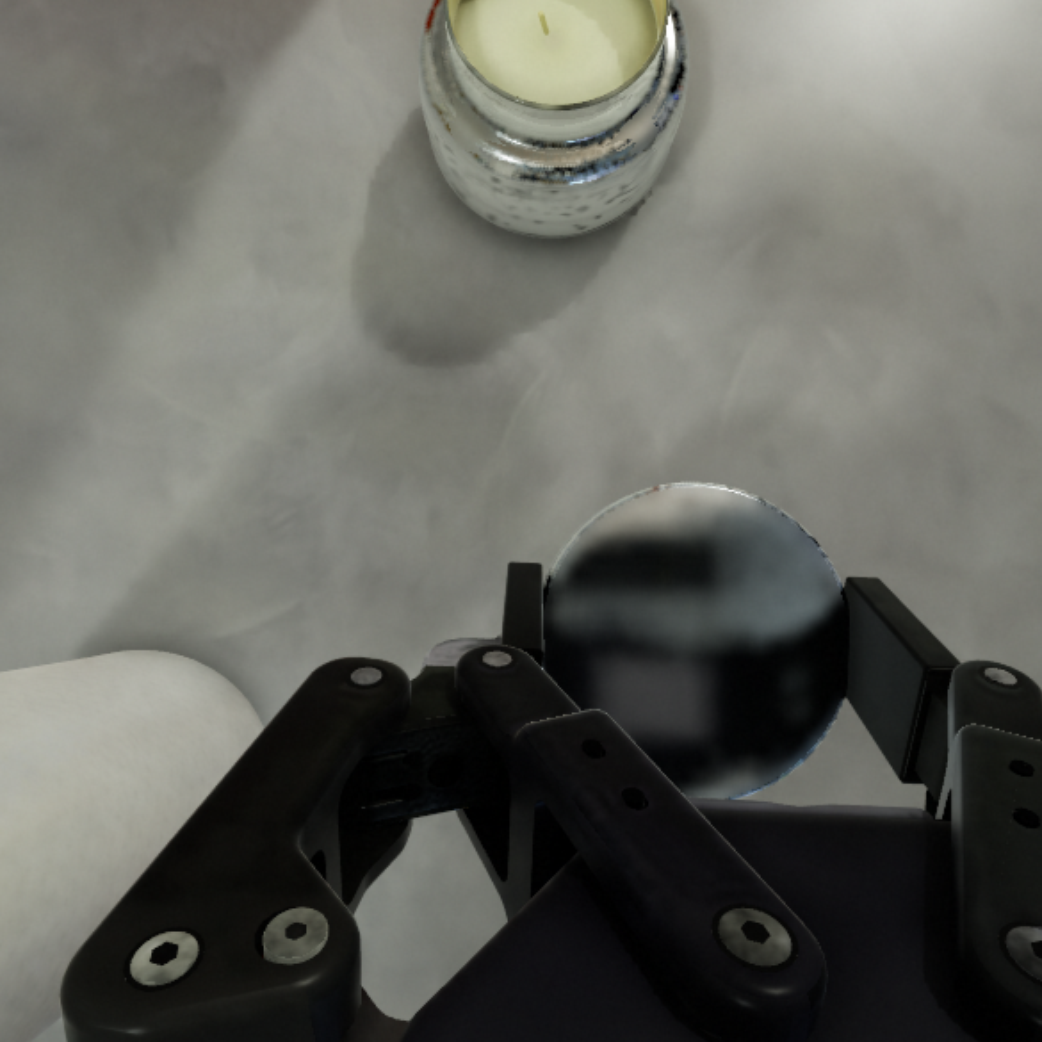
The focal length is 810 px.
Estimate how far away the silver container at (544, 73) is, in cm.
22.8
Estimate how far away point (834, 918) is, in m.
0.079
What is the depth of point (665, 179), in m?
0.269
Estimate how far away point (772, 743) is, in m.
0.157
